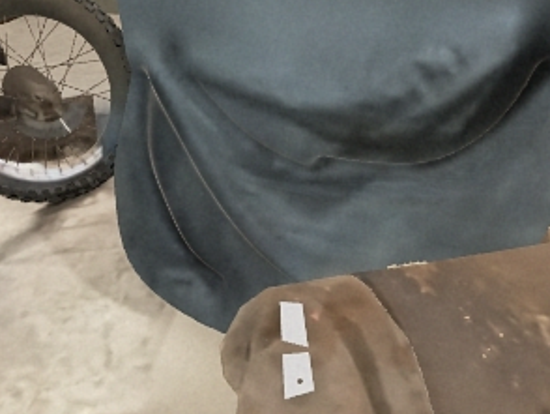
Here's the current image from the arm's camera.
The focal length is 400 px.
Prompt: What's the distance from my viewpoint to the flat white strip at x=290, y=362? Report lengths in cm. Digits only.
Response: 23.3

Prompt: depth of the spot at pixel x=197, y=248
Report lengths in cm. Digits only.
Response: 75.1

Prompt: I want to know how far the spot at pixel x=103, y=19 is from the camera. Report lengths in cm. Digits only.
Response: 117.5

